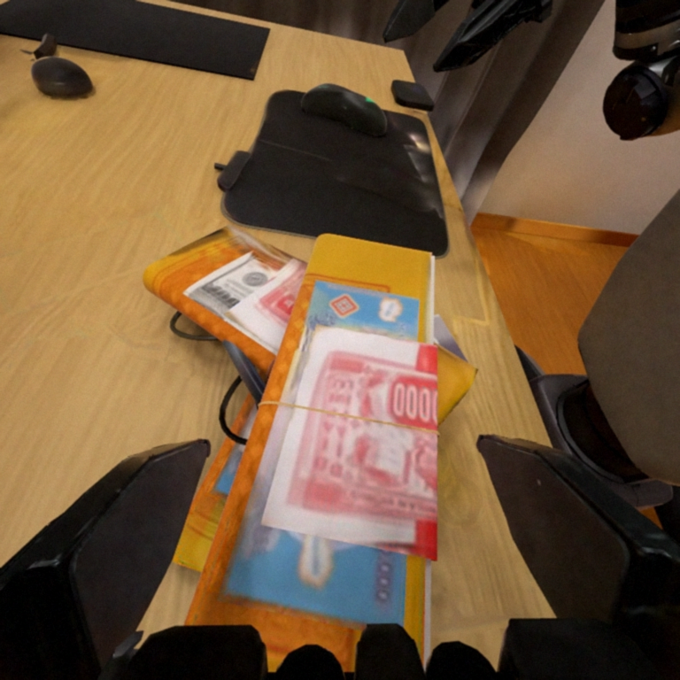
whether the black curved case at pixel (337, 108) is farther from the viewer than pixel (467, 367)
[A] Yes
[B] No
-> A
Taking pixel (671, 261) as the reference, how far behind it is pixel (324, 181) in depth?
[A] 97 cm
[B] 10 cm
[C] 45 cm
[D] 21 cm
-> D
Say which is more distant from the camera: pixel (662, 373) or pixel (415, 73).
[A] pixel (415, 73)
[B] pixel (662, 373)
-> A
